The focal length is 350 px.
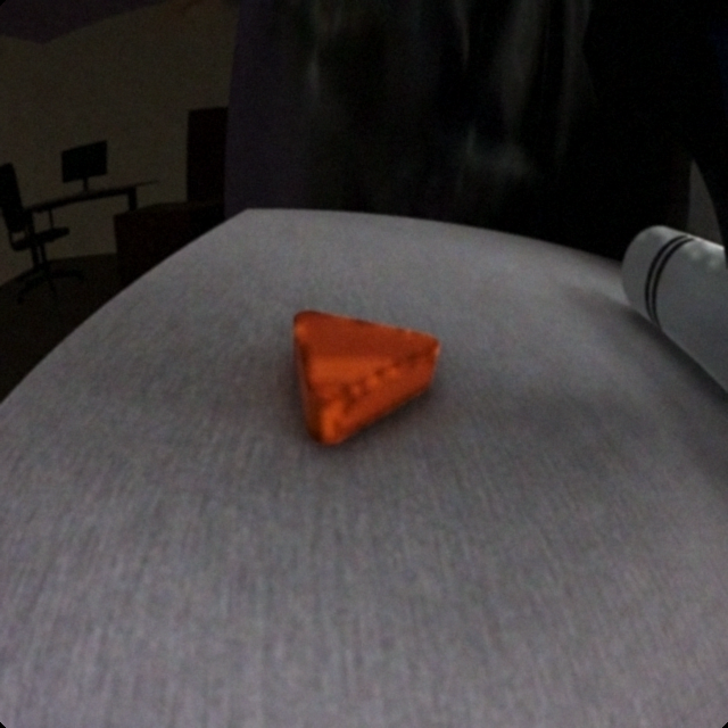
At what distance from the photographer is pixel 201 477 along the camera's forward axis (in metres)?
0.061

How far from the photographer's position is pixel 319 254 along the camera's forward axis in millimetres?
209

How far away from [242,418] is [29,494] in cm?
5.4

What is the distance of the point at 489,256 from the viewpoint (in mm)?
267

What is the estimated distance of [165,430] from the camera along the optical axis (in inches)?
2.77

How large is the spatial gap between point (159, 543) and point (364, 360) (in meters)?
0.056

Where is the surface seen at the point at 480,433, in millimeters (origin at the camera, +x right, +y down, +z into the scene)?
(28, 17, 81)

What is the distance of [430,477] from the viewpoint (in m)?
0.068

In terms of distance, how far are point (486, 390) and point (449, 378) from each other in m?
0.011

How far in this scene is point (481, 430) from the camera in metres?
0.082

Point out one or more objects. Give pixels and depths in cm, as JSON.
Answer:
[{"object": "orange block", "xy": [337, 389], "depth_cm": 6.7}]

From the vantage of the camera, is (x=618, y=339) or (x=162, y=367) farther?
(x=618, y=339)

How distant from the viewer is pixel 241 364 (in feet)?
0.317

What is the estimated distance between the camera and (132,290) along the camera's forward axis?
14.0 centimetres

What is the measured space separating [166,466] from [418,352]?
0.062 meters

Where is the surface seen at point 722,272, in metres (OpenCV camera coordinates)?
(0.174, -0.044, 0.102)

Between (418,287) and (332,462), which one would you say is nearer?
(332,462)

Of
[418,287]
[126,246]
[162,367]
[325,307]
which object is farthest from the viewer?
[126,246]
